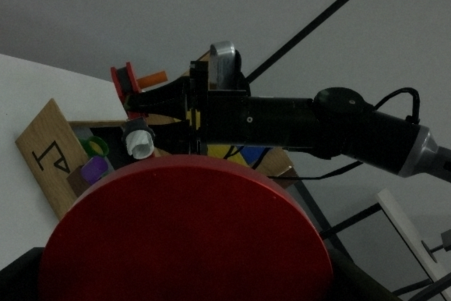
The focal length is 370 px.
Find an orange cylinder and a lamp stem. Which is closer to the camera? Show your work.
Orange cylinder: at (162, 75), depth ≈ 45.0 cm
Lamp stem: at (138, 141), depth ≈ 35.7 cm
Depths: 35.7 < 45.0
Answer: lamp stem
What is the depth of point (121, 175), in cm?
9.6
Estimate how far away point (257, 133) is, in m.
0.40
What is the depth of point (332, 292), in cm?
10.8
